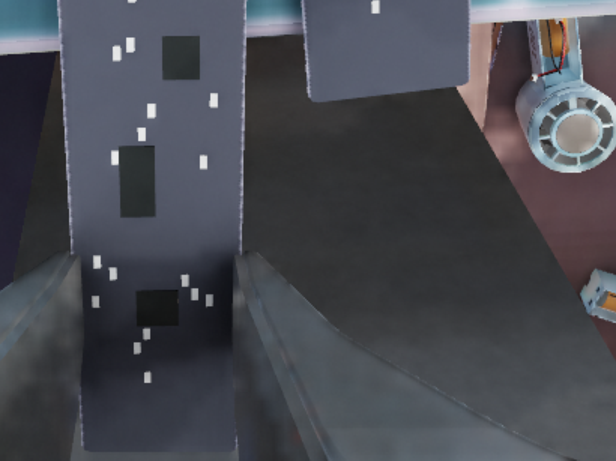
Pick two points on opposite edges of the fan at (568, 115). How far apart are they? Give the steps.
Physical size ~ 10.2 cm
Opposite edges: (527, 24), (592, 168)
Size in the image = sqrt((592 - 527)**2 + (168 - 24)**2) = 158 px
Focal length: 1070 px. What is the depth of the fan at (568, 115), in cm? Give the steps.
Distance from the camera = focal length * physical size / size in the image = 1070 * 10.2 / 158 = 69.1 cm
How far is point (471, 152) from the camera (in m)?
0.324
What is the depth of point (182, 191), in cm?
12.1
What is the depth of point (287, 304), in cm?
9.6
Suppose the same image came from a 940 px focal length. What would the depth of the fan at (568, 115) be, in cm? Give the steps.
Distance from the camera = focal length * physical size / size in the image = 940 * 10.2 / 158 = 60.7 cm
